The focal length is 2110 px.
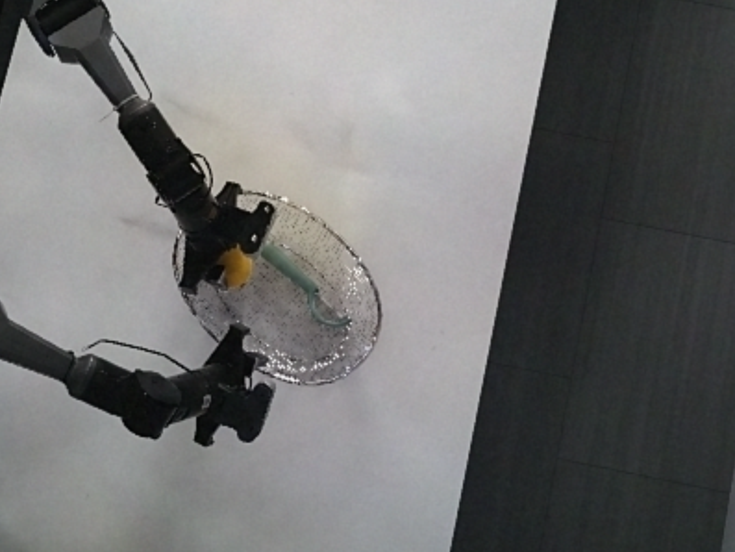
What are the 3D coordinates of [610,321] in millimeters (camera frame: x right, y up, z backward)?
(417, -78, -3629)

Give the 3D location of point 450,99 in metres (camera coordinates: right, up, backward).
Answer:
(0.117, 0.248, -2.946)

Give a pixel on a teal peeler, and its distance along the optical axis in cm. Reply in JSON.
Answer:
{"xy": [302, 280], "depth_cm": 284.5}

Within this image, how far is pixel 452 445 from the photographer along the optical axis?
2.81 meters

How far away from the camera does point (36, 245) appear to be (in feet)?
9.51

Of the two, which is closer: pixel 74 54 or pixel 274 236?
pixel 74 54

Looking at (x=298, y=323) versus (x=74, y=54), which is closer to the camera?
(x=74, y=54)

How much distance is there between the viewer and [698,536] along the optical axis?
3527 mm

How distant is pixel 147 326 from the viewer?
112.75 inches

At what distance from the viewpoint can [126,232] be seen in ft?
9.52

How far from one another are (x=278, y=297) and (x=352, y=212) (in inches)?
6.21

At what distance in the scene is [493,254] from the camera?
113.53 inches

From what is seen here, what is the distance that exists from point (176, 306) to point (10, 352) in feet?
1.41

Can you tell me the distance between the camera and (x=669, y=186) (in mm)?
3693

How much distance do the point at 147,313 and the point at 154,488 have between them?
24.0 cm

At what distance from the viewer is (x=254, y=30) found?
2.98 metres

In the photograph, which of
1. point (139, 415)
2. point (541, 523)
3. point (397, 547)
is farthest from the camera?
point (541, 523)

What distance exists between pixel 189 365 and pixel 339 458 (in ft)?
0.79
